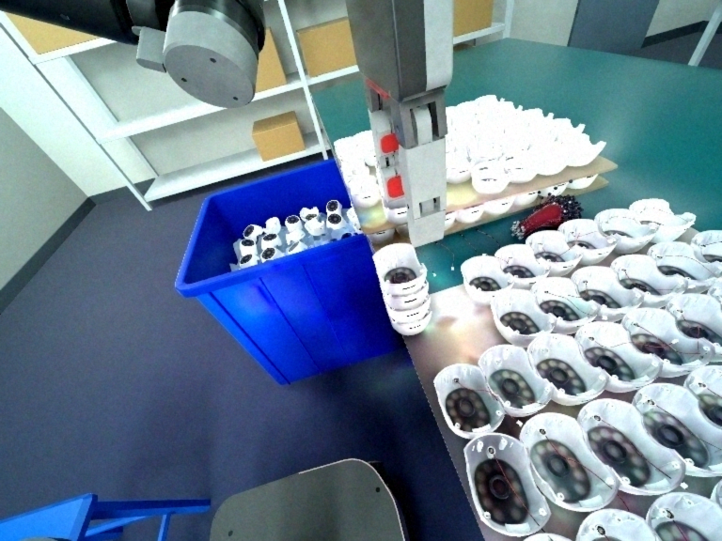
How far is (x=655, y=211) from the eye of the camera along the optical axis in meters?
0.510

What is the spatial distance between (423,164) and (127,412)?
1.739 meters

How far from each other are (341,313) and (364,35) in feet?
2.851

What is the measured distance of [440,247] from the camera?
58.1 centimetres

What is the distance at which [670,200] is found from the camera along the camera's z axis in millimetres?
550

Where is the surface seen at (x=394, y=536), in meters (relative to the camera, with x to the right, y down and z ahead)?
(0.080, 0.638, 0.695)

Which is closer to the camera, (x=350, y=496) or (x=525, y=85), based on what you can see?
(x=350, y=496)

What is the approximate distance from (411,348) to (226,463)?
1086mm

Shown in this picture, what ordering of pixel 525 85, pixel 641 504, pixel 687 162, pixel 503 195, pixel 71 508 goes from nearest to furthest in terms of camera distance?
pixel 641 504 < pixel 503 195 < pixel 687 162 < pixel 71 508 < pixel 525 85

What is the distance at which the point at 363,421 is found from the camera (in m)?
1.118

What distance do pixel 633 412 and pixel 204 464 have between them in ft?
4.423

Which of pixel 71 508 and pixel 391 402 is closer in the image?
pixel 71 508

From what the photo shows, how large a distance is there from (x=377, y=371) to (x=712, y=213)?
1.062m

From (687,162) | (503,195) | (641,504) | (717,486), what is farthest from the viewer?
(687,162)

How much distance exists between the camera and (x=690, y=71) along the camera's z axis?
0.918 m

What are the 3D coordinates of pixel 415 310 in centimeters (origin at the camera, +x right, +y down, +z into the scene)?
(7.7, 5.6, 40.7)

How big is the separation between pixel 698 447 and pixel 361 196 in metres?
0.578

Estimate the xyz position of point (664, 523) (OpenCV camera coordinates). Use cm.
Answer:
(27.7, 23.2, 26.5)

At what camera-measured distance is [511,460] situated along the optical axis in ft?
1.030

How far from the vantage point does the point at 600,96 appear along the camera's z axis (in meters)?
0.920

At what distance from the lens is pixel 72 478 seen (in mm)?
1178

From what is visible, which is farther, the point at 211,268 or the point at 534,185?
the point at 211,268

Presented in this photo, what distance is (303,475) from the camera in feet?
2.684
